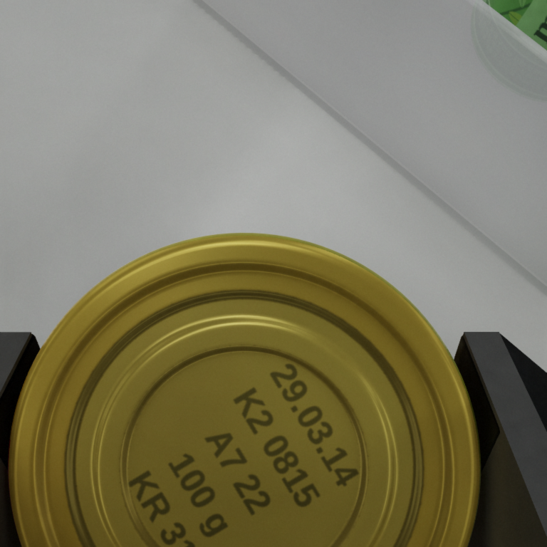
> Which is farther from the spot the photo was taken from, point 130,208 or point 74,491?
point 130,208
> Need depth of point 226,264 from the camera. Report lengths in cm. Leave out the unit.
7.9
> Depth to point 146,446, please. Report lengths in cm. Leave out the unit.
8.1
> Report the depth value at point 112,528. Report lengths in cm. Leave out the unit.
8.0
